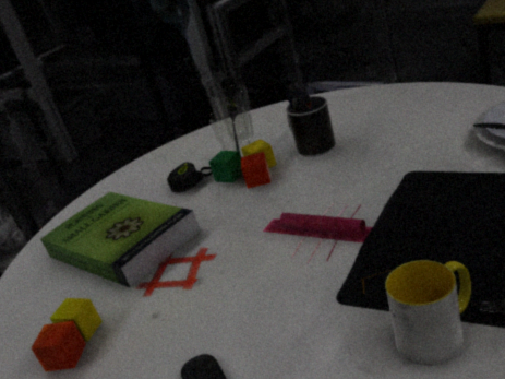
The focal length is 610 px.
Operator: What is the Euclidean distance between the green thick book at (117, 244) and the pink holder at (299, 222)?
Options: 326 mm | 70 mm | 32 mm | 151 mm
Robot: 326 mm
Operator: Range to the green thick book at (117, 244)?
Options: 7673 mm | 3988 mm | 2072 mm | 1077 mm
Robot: 1077 mm
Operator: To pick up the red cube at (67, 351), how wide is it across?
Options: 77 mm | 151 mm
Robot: 77 mm
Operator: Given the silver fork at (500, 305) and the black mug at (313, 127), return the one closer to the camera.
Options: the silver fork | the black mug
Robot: the silver fork
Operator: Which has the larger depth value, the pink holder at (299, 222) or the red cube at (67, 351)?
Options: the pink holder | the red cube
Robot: the pink holder
